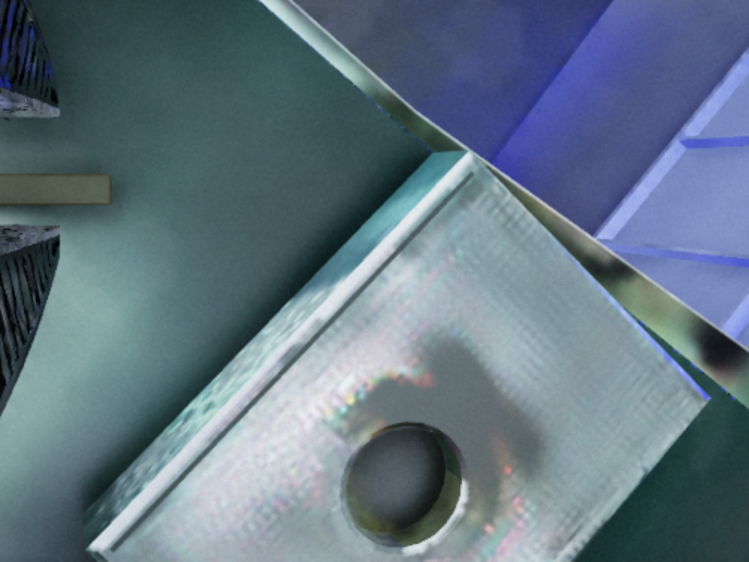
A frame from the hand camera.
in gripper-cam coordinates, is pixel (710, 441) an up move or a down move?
down
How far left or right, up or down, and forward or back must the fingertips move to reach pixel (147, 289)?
0.9 cm right / 2.3 cm down / 2.8 cm forward
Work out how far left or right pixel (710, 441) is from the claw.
12.6 cm right
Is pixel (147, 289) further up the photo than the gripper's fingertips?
no
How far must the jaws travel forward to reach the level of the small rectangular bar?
1.7 cm
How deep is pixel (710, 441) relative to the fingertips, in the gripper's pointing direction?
8.3 cm
